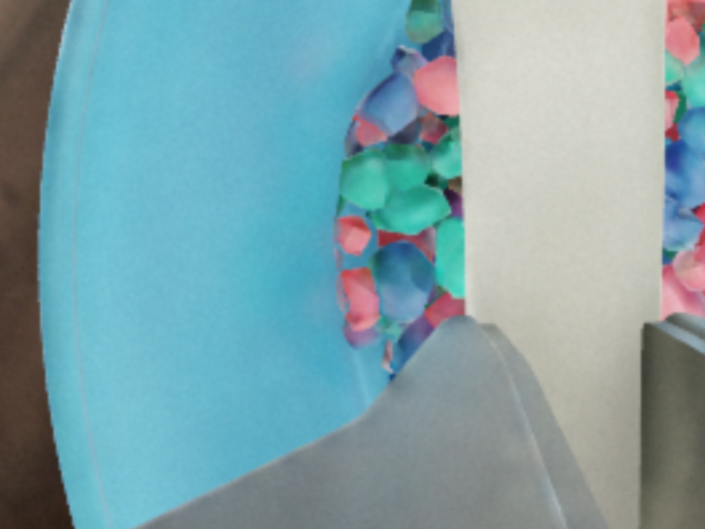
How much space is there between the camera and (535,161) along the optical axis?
0.305 ft

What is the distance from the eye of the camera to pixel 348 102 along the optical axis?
19.8 cm

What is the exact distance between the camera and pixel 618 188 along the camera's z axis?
93 mm

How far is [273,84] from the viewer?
18.1cm

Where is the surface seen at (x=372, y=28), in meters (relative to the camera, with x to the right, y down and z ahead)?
(0.002, -0.027, 0.198)

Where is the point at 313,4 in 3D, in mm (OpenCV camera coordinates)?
(-4, -28, 184)

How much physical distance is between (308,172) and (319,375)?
0.88 inches

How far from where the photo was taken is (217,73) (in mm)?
170

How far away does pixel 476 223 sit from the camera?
9.4 centimetres

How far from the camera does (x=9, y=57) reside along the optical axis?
21.6cm

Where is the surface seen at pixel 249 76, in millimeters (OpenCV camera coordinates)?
(-10, -19, 176)

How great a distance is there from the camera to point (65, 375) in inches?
5.84

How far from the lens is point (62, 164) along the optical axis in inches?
5.84
